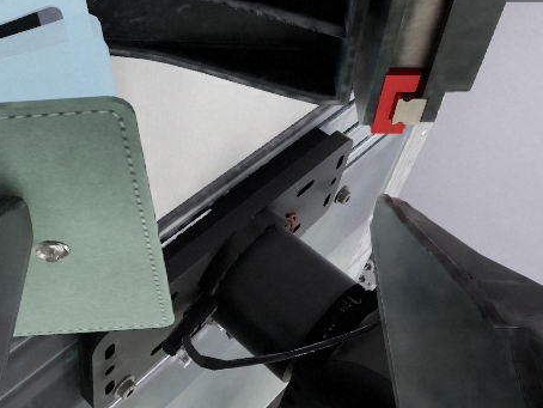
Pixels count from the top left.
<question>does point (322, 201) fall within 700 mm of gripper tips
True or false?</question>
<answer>True</answer>
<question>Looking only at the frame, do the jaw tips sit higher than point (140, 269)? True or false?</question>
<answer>True</answer>
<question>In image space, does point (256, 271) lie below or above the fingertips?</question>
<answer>Below</answer>
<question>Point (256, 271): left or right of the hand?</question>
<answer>Right</answer>
